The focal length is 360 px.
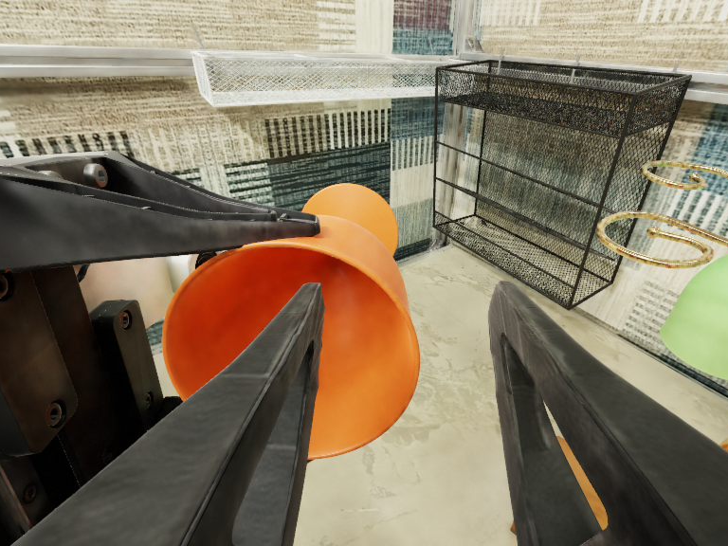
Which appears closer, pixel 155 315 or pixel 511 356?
pixel 511 356

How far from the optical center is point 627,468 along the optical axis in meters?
0.042

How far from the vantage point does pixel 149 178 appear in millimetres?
126

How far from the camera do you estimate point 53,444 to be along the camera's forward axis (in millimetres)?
136

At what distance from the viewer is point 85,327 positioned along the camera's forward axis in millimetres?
133

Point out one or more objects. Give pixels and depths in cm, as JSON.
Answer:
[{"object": "white wire basket", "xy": [210, 56], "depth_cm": 42.3}, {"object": "black mesh shelf organizer", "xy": [675, 108], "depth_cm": 40.7}]

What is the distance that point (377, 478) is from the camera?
400 mm

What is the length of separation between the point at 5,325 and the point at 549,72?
65.7 centimetres

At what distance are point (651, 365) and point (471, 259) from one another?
0.377m

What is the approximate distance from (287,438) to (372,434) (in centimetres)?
5.4

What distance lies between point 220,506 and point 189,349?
0.098 meters

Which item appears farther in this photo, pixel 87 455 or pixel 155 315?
pixel 155 315

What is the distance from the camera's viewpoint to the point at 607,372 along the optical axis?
0.057 metres

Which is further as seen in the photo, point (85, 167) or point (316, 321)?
point (85, 167)

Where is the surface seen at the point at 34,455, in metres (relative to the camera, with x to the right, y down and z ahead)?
(-0.107, 0.060, 0.128)

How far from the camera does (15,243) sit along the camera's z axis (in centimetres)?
8.3

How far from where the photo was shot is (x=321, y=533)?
0.360 metres

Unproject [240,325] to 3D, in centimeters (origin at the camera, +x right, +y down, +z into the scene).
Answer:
(-5.5, 2.4, 16.8)
